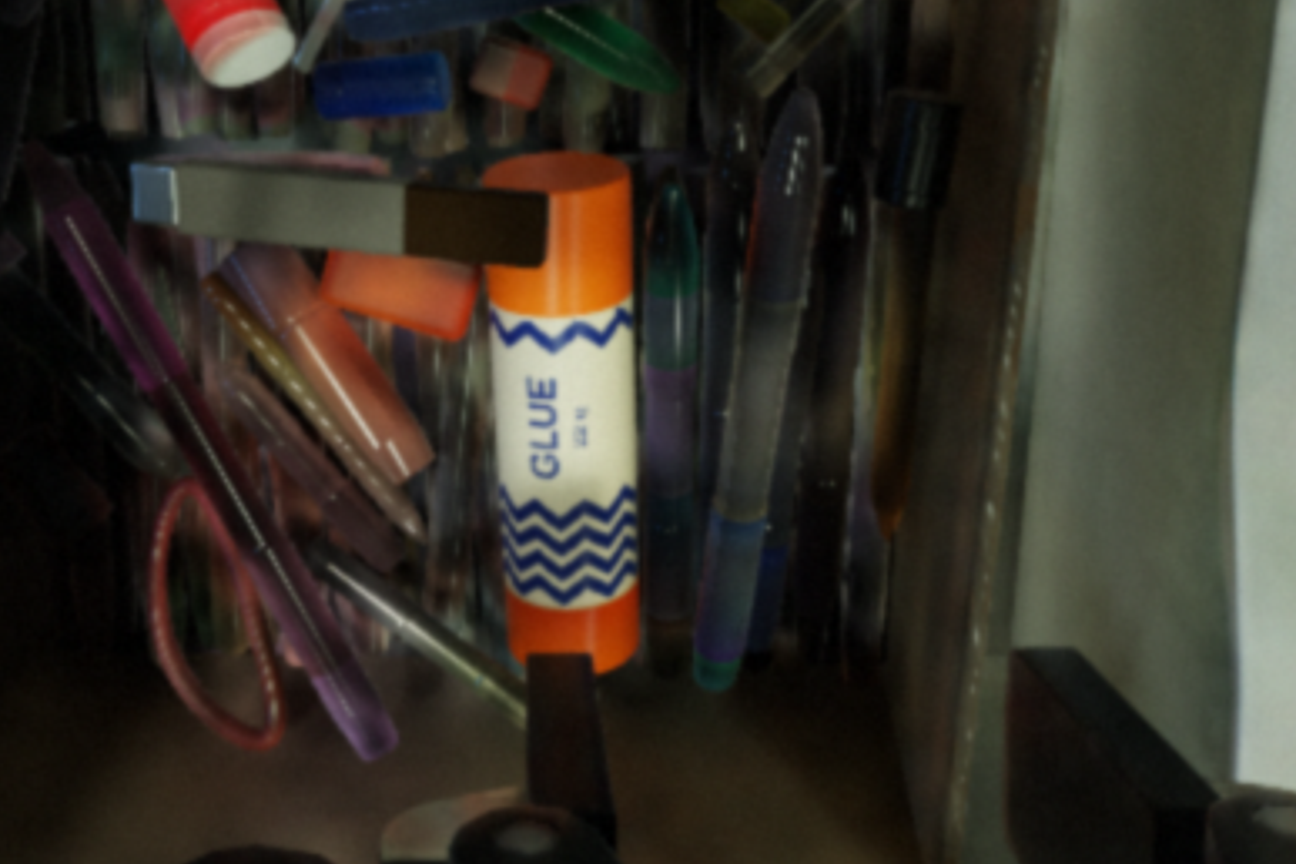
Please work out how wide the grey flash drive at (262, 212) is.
1.4 centimetres
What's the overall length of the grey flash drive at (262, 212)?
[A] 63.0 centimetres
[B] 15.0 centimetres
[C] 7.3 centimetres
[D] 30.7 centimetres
C
